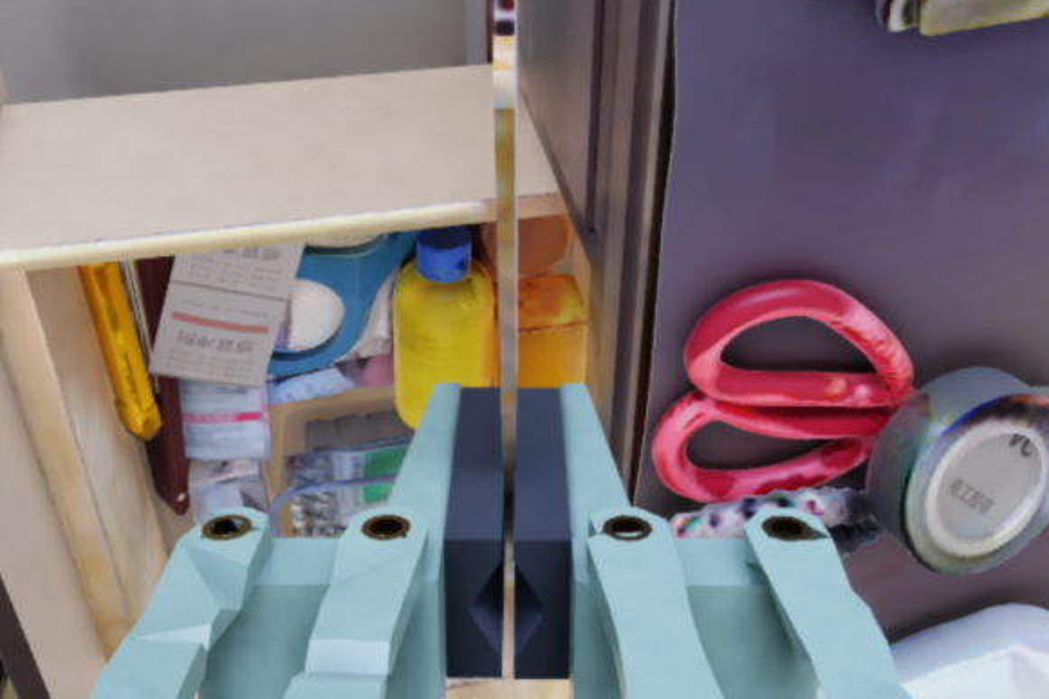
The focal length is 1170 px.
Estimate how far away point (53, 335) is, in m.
0.56
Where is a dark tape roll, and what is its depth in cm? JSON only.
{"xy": [990, 495], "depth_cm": 37.3}
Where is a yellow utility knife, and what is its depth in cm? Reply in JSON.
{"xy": [120, 363], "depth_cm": 65.0}
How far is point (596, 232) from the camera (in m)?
0.47
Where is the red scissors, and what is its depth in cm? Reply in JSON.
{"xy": [833, 409], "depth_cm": 37.3}
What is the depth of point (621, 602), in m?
0.13
